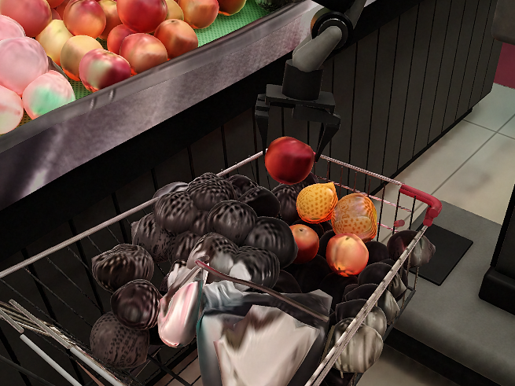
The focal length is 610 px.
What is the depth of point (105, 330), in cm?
100.3
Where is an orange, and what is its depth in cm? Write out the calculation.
Pixel: (354, 216)
Edges: (331, 218), (377, 218)
Size in pixels = 377 - 331 = 46 px
True size ≈ 8.5 cm
Depth = focal length · true size / size in pixels = 610 · 8.5 / 46 = 112.7 cm
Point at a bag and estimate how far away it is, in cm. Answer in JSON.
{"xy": [243, 336], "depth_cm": 85.9}
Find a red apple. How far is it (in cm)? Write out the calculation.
Pixel: (292, 166)
Edges: (266, 150), (310, 172)
Size in pixels = √((310 - 266)² + (172 - 150)²) = 49 px
True size ≈ 7.6 cm
Depth = focal length · true size / size in pixels = 610 · 7.6 / 49 = 94.6 cm
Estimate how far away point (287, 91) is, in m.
0.893
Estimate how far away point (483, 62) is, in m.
2.225
